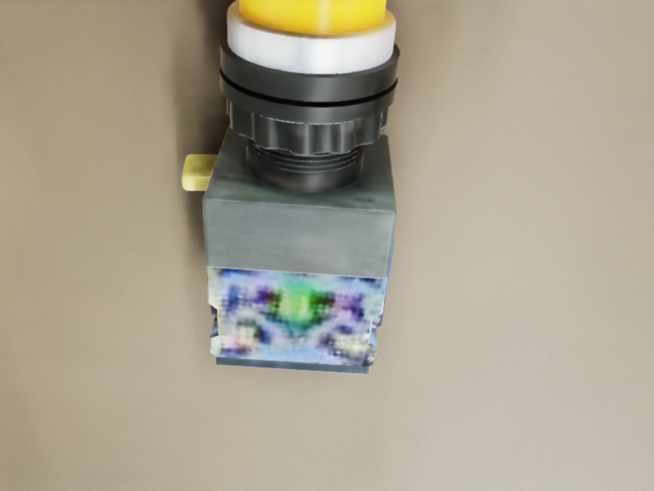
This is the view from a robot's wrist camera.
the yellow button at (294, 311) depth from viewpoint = 11.9 cm.
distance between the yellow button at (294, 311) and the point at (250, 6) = 5.3 cm.
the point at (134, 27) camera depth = 12.2 cm.
